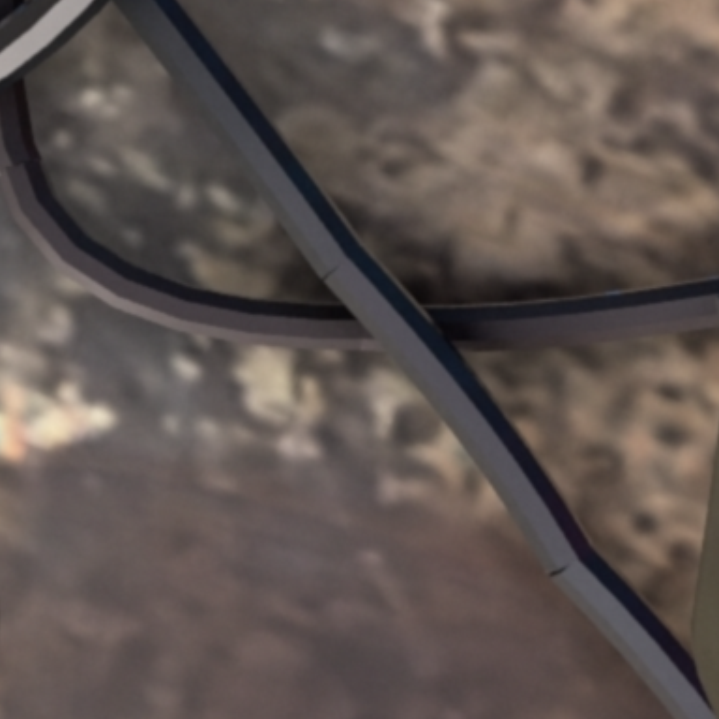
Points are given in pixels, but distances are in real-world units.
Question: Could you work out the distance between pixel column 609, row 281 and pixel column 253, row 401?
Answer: Roughly 5.7 centimeters.

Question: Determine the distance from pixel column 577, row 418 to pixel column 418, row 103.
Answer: About 5.4 centimeters.

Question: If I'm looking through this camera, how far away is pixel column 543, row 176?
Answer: Maybe 22.0 centimeters.

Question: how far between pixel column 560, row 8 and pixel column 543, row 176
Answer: That's roughly 2.6 centimeters.

